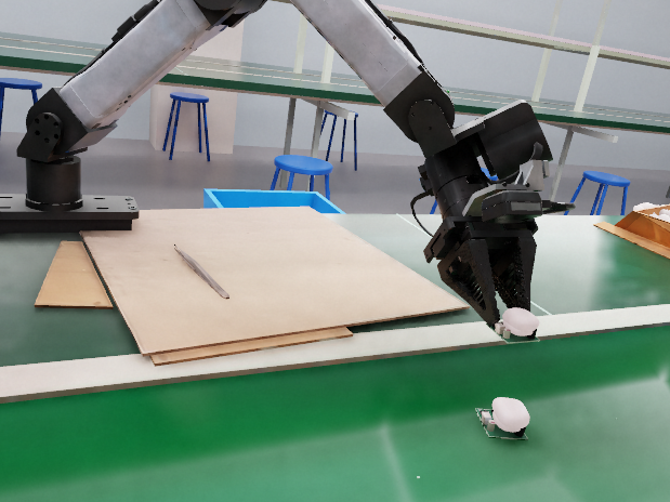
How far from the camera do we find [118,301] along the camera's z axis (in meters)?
0.589

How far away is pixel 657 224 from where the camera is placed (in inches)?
41.96

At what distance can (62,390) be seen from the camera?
457 mm

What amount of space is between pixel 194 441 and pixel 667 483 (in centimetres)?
37.2

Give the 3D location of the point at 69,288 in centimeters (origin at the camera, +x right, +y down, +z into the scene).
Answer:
(-27.3, 3.8, 60.6)

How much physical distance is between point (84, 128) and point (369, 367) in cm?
42.0

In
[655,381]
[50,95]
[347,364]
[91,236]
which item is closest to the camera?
[347,364]

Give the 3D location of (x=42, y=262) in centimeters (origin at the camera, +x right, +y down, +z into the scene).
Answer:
(-32.8, 1.3, 66.2)

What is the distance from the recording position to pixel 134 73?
0.651 meters

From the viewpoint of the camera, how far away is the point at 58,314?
0.563 metres

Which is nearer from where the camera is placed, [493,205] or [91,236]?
[493,205]

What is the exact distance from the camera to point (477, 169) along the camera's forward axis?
2.048 ft

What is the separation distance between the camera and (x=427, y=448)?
0.464m

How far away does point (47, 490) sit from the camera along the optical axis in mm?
371

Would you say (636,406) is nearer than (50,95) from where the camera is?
Yes

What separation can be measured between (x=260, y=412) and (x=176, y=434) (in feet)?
0.226

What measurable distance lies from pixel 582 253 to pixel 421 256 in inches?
12.71
